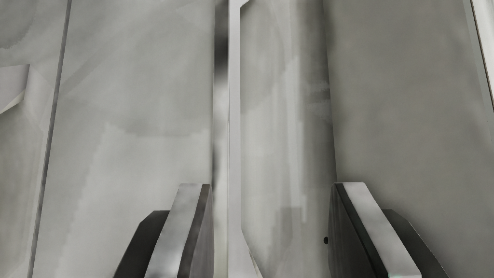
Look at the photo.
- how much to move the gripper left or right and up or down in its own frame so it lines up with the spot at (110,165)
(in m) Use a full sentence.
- It's 0.072 m to the left and 0.031 m down in the gripper's frame.
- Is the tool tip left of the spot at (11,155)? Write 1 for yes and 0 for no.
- 0
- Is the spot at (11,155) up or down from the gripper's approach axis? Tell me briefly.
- Move down.
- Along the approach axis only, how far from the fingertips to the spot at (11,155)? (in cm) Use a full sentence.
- Measured along the approach axis, the fingertips are short of the spot at (11,155) by 17.0 cm.
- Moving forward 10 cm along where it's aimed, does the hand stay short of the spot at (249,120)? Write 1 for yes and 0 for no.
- 0
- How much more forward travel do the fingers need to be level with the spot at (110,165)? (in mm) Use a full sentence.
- The approach-axis offset between the TCP and the spot at (110,165) is 109 mm.
